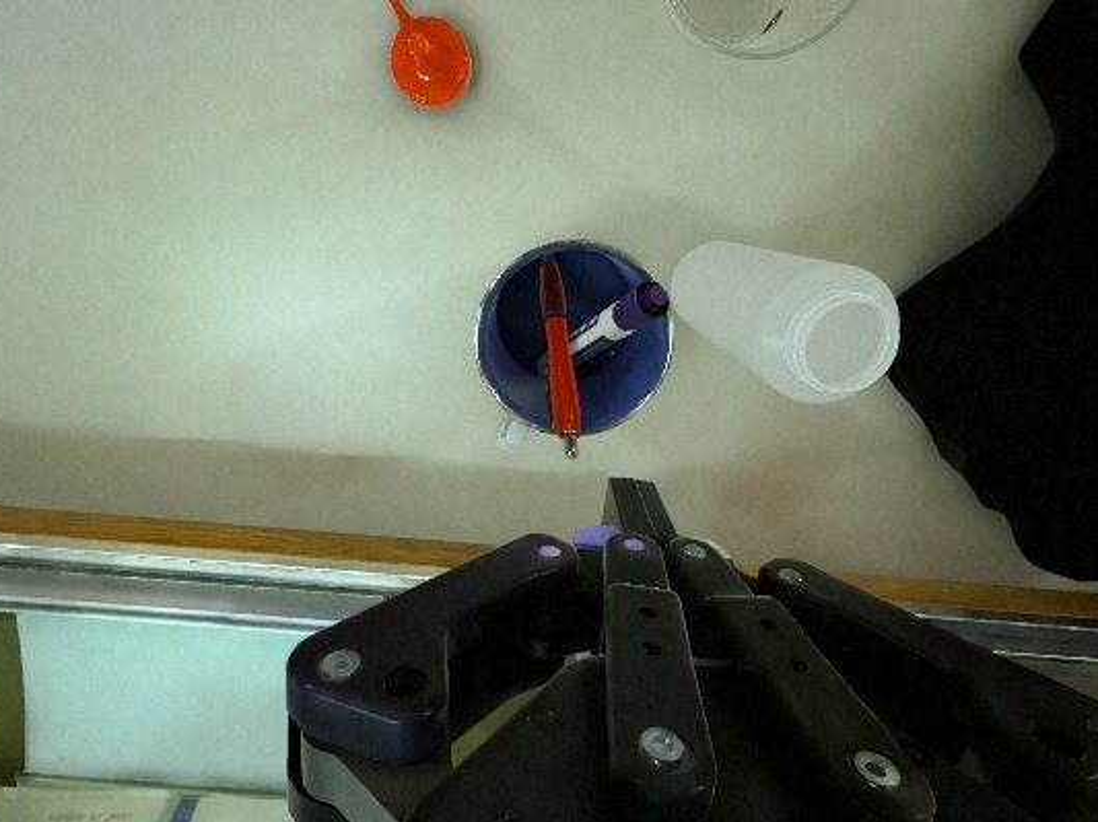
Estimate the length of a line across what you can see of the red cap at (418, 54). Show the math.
Physical span ≈ 4.2 cm
Edge pixels: (389, 54), (469, 54)
Apparent span = 469 − 389 = 80 px
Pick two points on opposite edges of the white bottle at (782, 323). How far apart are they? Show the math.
Physical span ≈ 5.6 cm
Edge pixels: (770, 387), (795, 255)
Apparent span = √((795 − 770)² + (387 − 255)²) = 134 px
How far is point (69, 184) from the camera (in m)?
0.348
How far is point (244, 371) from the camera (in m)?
0.385
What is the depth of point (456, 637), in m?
0.097
